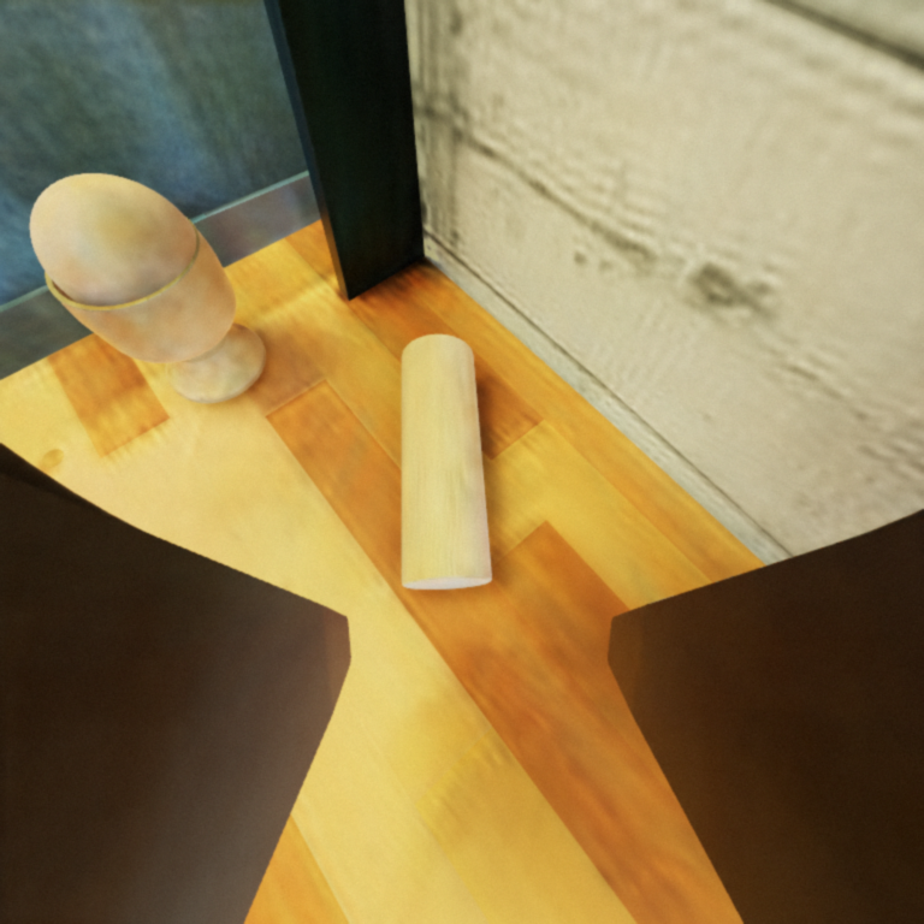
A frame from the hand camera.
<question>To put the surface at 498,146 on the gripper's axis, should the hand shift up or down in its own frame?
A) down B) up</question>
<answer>B</answer>
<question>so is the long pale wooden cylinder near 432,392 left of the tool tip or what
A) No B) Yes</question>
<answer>B</answer>
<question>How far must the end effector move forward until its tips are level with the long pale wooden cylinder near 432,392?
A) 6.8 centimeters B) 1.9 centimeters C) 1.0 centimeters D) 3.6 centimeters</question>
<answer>A</answer>
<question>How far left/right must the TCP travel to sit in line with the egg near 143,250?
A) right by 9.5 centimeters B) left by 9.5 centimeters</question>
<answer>B</answer>
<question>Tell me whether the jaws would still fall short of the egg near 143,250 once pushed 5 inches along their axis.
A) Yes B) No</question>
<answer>B</answer>
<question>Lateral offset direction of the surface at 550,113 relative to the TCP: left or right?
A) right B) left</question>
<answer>A</answer>
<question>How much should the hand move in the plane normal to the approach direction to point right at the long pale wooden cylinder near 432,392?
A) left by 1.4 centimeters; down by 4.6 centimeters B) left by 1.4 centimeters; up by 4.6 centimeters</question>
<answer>B</answer>
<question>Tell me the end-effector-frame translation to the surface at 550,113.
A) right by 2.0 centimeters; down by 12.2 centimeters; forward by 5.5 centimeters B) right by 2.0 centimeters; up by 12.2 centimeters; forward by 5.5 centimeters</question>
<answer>B</answer>
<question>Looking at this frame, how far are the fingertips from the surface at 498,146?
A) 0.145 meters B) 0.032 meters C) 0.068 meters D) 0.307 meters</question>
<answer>A</answer>
